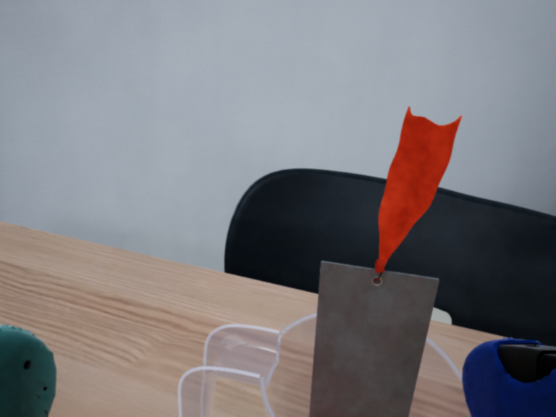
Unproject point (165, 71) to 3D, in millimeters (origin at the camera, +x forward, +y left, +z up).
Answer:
(937, 255, 311)

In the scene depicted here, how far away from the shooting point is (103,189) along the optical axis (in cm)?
101.2

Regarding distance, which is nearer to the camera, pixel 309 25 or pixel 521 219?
pixel 521 219

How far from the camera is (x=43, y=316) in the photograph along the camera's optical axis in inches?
13.79

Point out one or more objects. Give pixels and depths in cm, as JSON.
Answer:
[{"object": "grey metal plate", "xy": [371, 381], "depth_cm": 17.6}]

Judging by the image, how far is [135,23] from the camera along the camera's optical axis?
2.888 feet

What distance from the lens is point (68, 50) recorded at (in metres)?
0.868

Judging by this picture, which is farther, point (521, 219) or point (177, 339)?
point (521, 219)

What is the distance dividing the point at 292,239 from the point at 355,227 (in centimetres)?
7.8

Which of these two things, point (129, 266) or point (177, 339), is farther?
point (129, 266)

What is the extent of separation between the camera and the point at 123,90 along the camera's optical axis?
0.929m

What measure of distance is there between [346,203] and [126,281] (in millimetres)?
260

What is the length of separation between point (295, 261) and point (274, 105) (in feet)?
2.047

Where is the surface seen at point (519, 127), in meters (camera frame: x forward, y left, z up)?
(1.283, -0.750, 0.251)

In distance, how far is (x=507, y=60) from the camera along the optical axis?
3.833 feet

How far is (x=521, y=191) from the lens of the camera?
4.599ft

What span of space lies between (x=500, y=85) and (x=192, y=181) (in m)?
0.921

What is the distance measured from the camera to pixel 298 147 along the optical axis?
3.631ft
